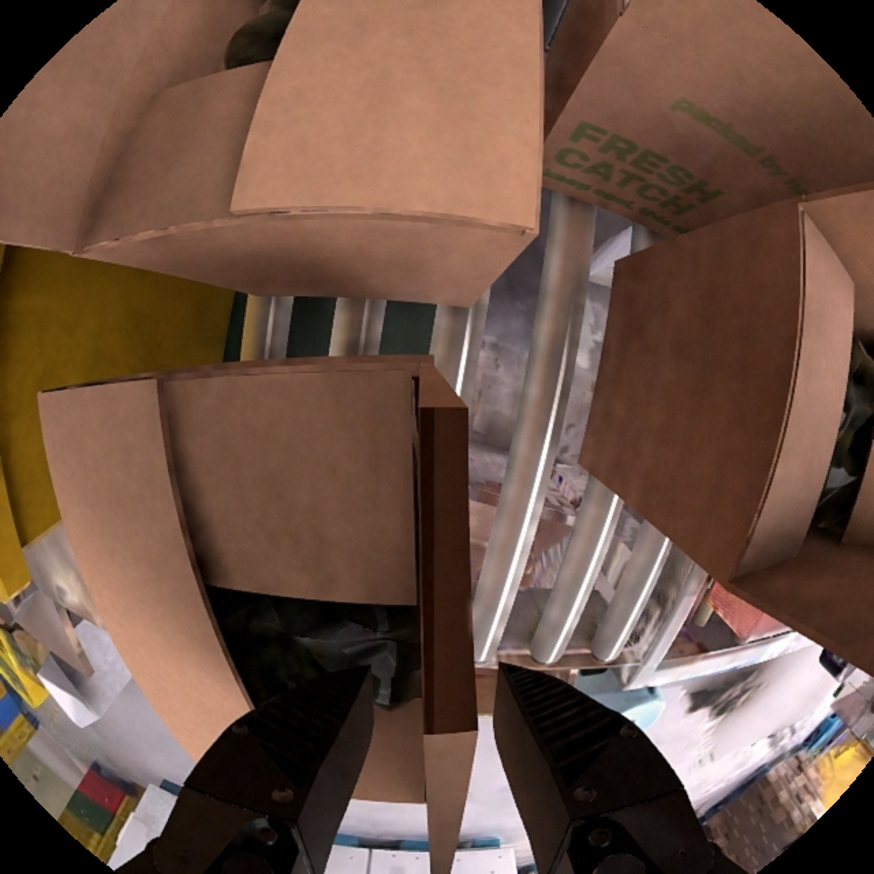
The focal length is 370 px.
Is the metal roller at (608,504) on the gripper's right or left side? right
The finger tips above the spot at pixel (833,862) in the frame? yes
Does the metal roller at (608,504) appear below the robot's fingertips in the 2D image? no
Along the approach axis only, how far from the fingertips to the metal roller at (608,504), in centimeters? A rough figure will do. 10 cm
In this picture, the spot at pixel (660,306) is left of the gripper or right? right
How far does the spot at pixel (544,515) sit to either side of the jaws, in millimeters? right 138 mm
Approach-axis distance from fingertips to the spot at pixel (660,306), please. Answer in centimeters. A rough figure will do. 2 cm
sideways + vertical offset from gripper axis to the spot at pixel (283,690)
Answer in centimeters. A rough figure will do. left 6 cm, down 2 cm
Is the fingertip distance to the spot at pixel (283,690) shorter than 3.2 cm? no
